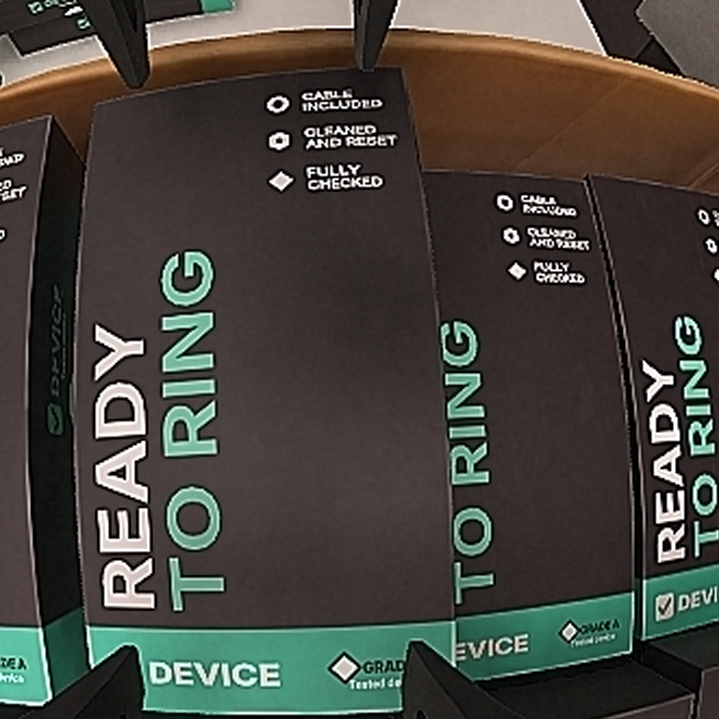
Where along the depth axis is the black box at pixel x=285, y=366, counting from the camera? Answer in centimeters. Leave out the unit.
14.8
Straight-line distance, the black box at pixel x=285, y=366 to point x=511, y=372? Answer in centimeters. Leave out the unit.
9.3
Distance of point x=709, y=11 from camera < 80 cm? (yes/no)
yes
